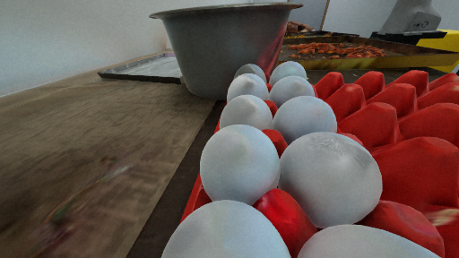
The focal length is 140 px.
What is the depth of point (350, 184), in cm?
5.4
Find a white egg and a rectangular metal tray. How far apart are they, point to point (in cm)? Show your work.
White egg: pixel (247, 173), depth ≈ 5.8 cm
Rectangular metal tray: pixel (163, 69), depth ≈ 47.2 cm
Gap in the image plane ≈ 31.6 cm
Depth gap = 47.2 − 5.8 = 41.4 cm
Straight-line distance = √(gap in the image plane² + depth gap²) = √(31.6² + 41.4²) = 52.1 cm
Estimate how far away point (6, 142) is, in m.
0.197
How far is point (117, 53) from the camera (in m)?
0.761
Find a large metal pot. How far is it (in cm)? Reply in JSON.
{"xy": [204, 36], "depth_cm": 18.2}
